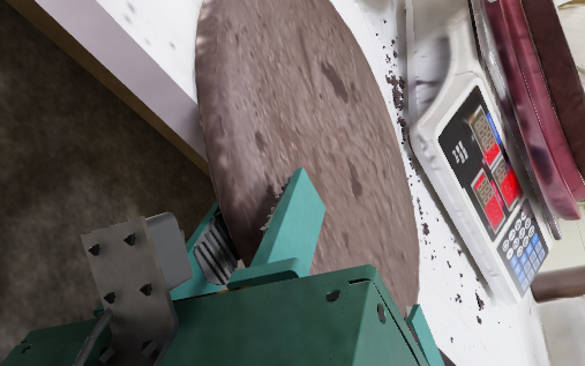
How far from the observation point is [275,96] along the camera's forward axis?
29.3 centimetres

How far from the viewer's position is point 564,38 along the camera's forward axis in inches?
22.40

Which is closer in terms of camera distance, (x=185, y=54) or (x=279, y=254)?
(x=279, y=254)

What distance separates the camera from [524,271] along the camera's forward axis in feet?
2.267

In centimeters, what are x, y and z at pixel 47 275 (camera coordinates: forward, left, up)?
(107.3, 49.3, -18.6)

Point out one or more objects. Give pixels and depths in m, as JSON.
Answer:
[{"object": "white digital scale", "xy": [442, 77], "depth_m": 0.563}, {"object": "dark red round dish", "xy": [552, 154], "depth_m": 0.596}]

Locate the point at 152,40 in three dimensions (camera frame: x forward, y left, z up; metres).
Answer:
(0.226, 0.060, 0.061)

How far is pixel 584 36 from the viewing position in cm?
98.2

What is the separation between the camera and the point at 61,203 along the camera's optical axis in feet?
3.755

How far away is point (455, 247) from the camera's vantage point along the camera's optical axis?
2.022 ft

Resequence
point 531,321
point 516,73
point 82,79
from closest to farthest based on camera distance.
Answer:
point 516,73 → point 531,321 → point 82,79

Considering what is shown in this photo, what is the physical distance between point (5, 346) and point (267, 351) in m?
1.004

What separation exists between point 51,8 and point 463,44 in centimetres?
47.4

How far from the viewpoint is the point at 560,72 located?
0.567 m

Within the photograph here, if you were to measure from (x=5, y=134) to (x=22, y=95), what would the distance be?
107 mm

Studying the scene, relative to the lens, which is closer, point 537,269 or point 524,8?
point 524,8

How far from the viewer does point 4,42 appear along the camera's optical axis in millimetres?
1115

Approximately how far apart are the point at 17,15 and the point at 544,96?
109.0cm
